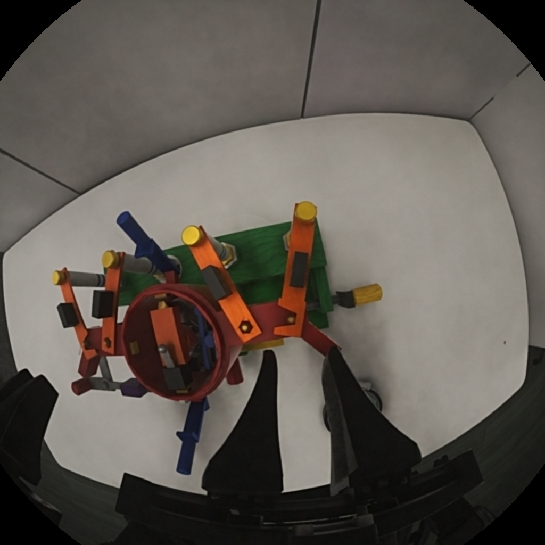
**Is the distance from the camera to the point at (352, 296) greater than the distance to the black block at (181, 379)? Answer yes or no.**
yes

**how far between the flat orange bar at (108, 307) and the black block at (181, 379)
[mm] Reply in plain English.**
Roughly 69 millimeters in a straight line.

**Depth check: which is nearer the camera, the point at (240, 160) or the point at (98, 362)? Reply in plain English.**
The point at (98, 362).

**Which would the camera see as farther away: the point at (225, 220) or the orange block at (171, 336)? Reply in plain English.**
The point at (225, 220) is the more distant one.

